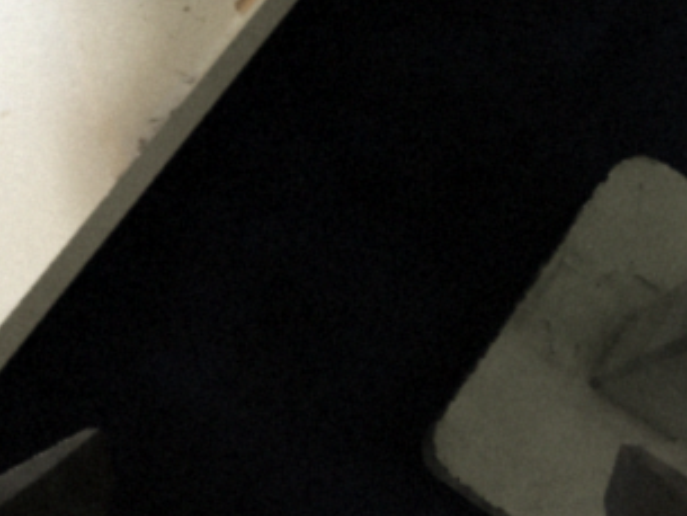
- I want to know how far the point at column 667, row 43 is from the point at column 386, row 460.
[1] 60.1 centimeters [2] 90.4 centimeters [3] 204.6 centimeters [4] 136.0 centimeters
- [2]
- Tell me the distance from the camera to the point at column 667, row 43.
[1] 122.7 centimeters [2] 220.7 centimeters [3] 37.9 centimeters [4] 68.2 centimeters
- [1]
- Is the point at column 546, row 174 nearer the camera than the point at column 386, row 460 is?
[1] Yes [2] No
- [2]
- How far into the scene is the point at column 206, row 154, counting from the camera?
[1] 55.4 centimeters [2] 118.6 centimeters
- [2]
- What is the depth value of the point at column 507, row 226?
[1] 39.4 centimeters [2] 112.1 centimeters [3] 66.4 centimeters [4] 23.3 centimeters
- [2]
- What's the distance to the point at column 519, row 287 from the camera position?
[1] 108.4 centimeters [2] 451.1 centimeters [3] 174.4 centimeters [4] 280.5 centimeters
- [1]
